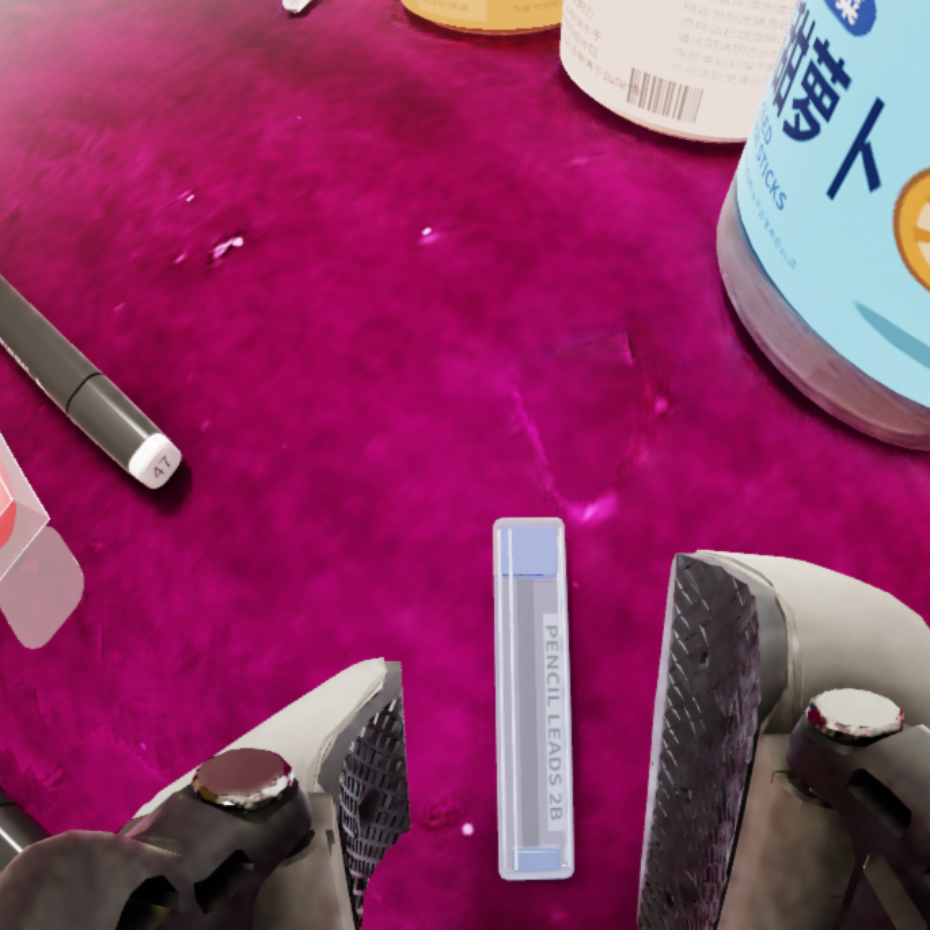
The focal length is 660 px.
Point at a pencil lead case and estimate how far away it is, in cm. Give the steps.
Position in the image: (526, 741)
Edge pixels: (495, 727), (571, 726)
Apparent size = √((571 − 495)² + (727 − 726)²) = 76 px
Physical size ≈ 1.5 cm
Depth = focal length × physical size / apparent size = 660 × 1.5 / 76 = 13.0 cm
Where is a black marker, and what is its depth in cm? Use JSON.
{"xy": [52, 361], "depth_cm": 14.2}
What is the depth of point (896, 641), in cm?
5.2
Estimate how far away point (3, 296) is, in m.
0.150
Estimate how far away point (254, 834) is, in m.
0.039
